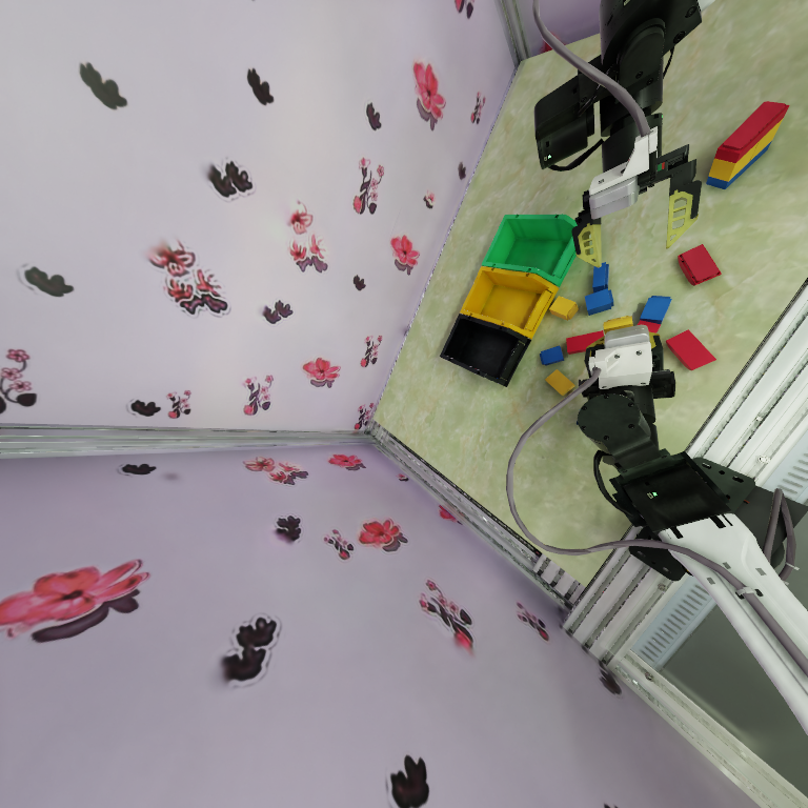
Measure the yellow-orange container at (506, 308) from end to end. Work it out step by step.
Physical size ≈ 18.1 cm
Opposite edges: (473, 284), (545, 311)
Size in the image = √((545 − 473)² + (311 − 284)²) = 77 px
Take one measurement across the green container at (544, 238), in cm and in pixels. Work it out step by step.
Physical size ≈ 12.4 cm
Opposite edges: (525, 272), (541, 214)
Size in the image = √((541 − 525)² + (272 − 214)²) = 60 px
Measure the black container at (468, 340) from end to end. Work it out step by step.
Physical size ≈ 18.5 cm
Opposite edges: (450, 331), (518, 363)
Size in the image = √((518 − 450)² + (363 − 331)²) = 75 px
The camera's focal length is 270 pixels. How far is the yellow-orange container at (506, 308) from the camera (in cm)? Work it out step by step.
Distance = focal length × physical size / size in the image = 270 × 18.1 / 77 = 63.5 cm
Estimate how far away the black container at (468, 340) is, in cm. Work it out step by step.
Distance = focal length × physical size / size in the image = 270 × 18.5 / 75 = 66.6 cm
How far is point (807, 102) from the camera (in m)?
0.41
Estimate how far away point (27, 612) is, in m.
0.27
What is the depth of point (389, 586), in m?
0.47
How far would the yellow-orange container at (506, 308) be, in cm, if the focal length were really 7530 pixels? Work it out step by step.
Distance = focal length × physical size / size in the image = 7530 × 18.1 / 77 = 1770.0 cm
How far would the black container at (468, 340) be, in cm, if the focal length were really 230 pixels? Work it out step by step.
Distance = focal length × physical size / size in the image = 230 × 18.5 / 75 = 56.7 cm
